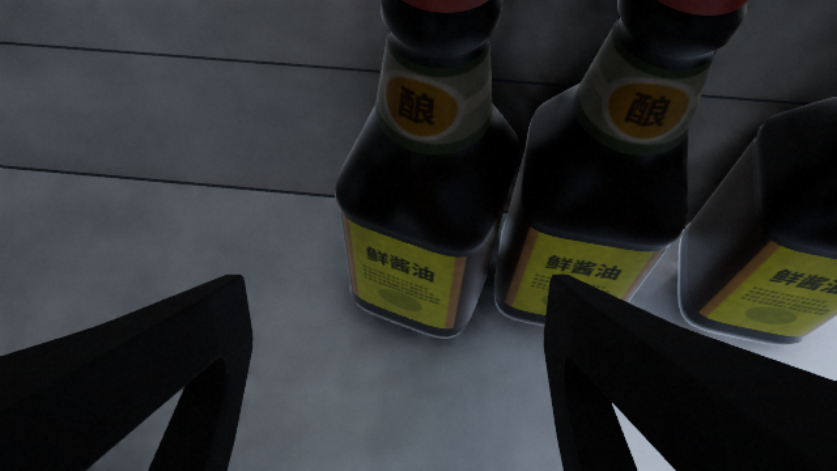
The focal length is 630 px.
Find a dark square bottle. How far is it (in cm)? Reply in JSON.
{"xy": [424, 141], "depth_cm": 20.1}
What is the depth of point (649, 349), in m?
0.06
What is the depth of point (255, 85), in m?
0.27
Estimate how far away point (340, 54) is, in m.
0.25
